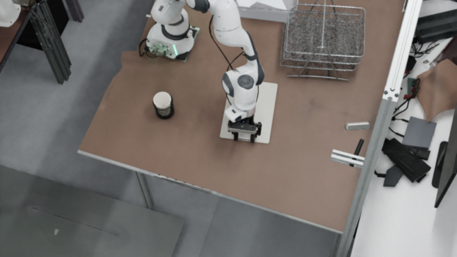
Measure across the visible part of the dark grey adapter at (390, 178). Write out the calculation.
True span: about 10.0 cm
Edge pixels: (385, 186), (398, 168)
Span in the image = sqrt((398 - 385)^2 + (186 - 168)^2) = 22 px
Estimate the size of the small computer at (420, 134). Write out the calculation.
True span: about 11.6 cm
Edge pixels: (405, 130), (431, 138)
Span in the image = sqrt((431 - 405)^2 + (138 - 130)^2) = 27 px
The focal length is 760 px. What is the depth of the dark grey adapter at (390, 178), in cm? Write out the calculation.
Depth = focal length * true span / span in the image = 760 * 10.0 / 22 = 345.5 cm
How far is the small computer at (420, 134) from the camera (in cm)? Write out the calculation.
Depth = focal length * true span / span in the image = 760 * 11.6 / 27 = 326.5 cm
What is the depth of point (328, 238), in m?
3.928
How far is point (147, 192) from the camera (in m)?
3.831
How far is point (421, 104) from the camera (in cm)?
339.1
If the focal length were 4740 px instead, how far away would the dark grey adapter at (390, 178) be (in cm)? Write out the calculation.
Depth = focal length * true span / span in the image = 4740 * 10.0 / 22 = 2154.5 cm
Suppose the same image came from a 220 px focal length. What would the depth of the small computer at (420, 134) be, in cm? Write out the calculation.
Depth = focal length * true span / span in the image = 220 * 11.6 / 27 = 94.5 cm
